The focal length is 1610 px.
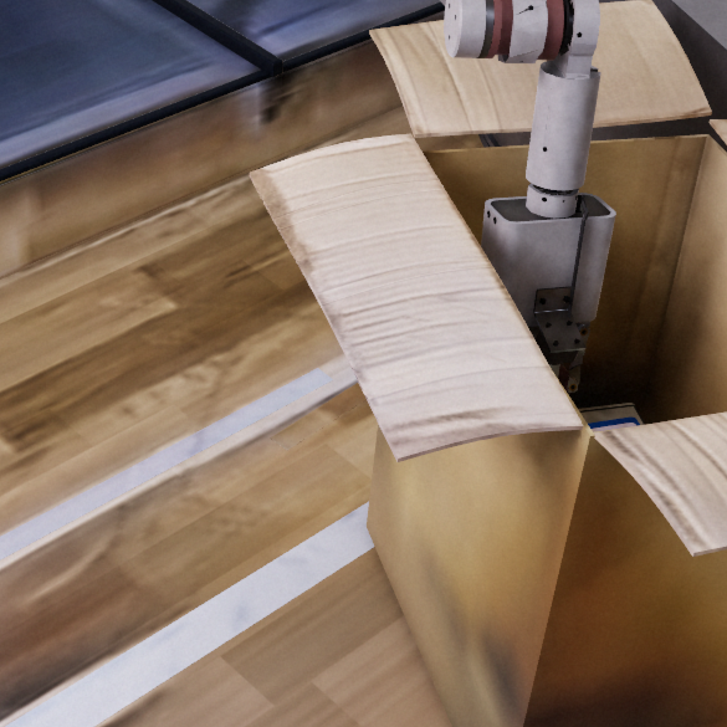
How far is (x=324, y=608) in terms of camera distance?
1.308 m

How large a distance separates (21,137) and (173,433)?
363mm

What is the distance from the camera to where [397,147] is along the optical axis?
1113 millimetres

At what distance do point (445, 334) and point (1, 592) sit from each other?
0.520m

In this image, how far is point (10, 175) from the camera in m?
1.553

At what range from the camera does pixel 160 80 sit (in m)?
1.714

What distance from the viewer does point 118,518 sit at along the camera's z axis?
1.368m

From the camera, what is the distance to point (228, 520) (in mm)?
1376

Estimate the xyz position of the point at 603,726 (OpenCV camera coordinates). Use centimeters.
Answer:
(16.7, 25.2, 110.0)

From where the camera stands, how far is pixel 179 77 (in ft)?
5.648

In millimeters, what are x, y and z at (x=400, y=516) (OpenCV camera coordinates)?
(30, 122, 1279)

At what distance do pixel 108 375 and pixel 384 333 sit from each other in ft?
1.967

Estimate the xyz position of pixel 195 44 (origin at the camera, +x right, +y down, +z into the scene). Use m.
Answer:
(-0.182, -0.345, 1.778)

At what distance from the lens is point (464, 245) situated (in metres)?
1.030

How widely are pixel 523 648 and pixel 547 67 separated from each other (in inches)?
14.99

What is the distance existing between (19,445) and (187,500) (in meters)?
0.162

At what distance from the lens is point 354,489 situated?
1.417 m
